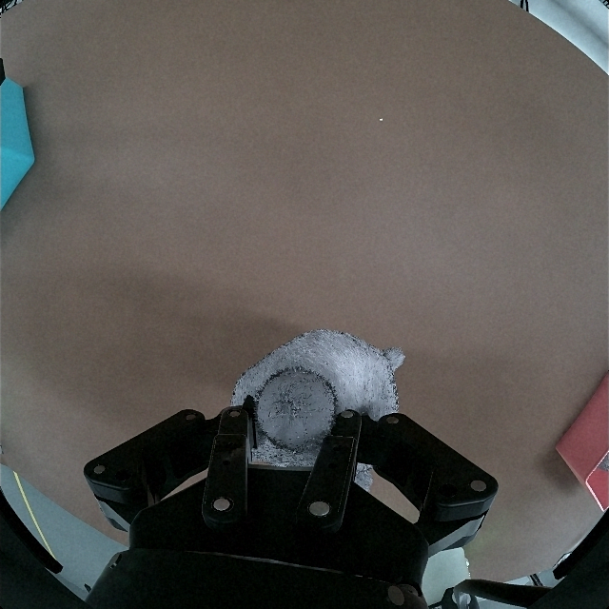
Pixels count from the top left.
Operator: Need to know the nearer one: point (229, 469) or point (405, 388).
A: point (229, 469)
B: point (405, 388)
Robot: A
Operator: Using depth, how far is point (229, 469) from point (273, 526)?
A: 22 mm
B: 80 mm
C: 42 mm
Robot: A
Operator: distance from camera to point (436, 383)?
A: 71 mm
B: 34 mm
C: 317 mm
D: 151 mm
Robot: C
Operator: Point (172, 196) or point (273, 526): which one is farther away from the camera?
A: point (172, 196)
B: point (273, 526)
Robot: A
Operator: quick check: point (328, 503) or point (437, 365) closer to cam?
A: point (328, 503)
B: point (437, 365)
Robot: A
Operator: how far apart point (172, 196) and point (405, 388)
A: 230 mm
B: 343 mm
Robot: B
